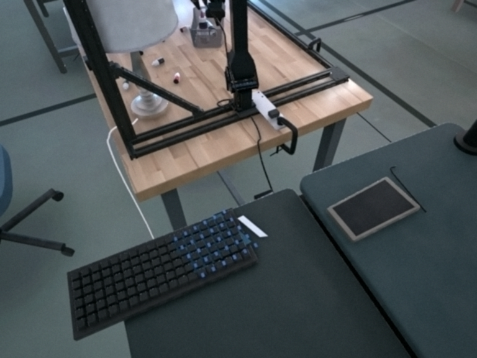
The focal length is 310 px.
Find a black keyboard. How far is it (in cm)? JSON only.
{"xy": [135, 281], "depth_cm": 61.0}
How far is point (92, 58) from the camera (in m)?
0.688
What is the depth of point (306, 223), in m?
0.699
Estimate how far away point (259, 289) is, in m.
0.610
